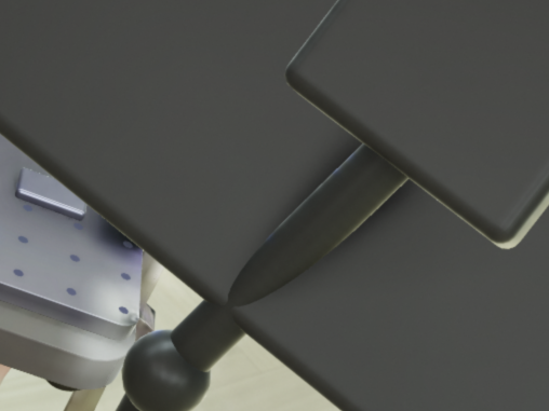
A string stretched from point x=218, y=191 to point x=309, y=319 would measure five centimetres.
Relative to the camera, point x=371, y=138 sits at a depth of fifty-nine centimetres.
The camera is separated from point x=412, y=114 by fifty-nine centimetres.
